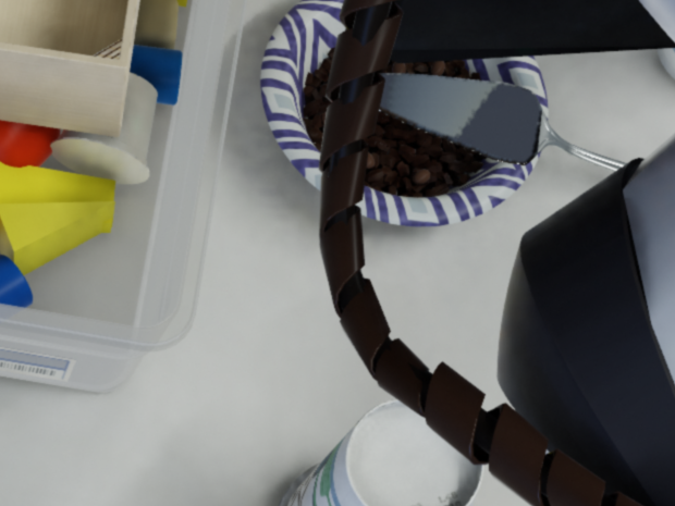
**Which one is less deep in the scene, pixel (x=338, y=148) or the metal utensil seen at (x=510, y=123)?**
pixel (x=338, y=148)

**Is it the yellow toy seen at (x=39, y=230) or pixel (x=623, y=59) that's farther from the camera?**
pixel (x=623, y=59)

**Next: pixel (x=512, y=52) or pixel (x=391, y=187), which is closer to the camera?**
pixel (x=512, y=52)

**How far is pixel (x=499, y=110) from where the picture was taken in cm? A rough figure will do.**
92 cm

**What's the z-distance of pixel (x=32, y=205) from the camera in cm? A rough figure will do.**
86 cm

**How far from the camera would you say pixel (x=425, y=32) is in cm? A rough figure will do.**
46 cm

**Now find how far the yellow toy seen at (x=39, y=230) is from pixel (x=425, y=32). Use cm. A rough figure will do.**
43 cm

